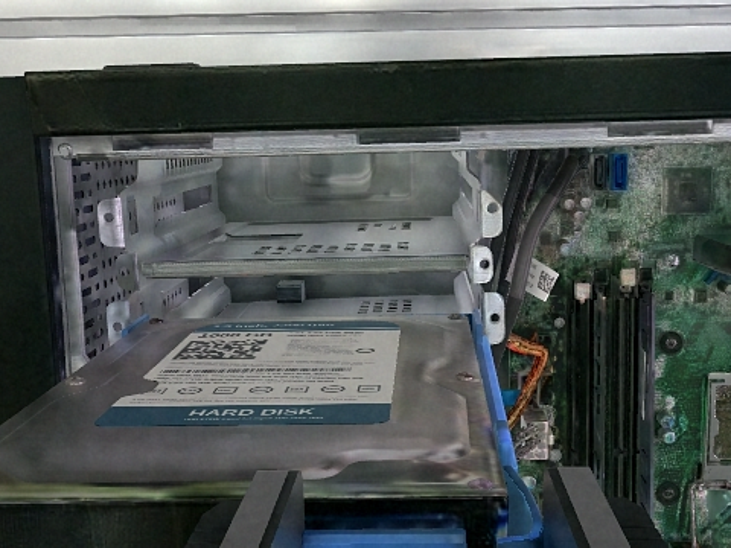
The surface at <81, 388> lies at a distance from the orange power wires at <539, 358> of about two hundred fifty-six millimetres.
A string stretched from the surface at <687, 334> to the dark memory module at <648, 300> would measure thirty-eight millimetres.
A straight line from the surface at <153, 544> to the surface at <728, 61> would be two hundred fourteen millimetres long.
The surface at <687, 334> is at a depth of four hundred fifty millimetres.
